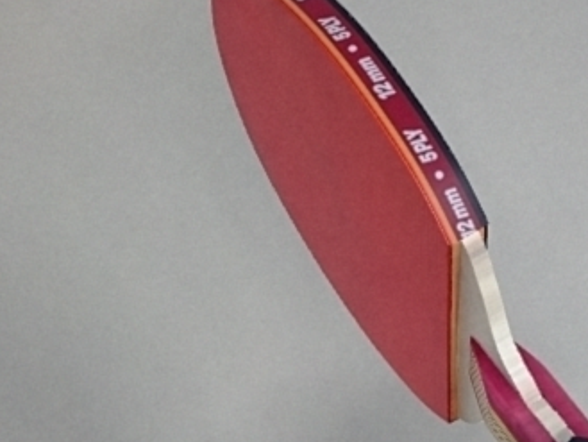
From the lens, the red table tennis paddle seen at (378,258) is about 415 mm away.
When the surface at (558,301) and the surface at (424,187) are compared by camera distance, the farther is the surface at (558,301).
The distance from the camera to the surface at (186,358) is 597 mm.
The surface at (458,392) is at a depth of 420 mm.
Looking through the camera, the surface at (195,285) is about 618 mm away.
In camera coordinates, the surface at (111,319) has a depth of 611 mm.
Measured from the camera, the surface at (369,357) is 590 mm away.
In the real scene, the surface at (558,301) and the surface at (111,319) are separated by 207 mm, point to point.
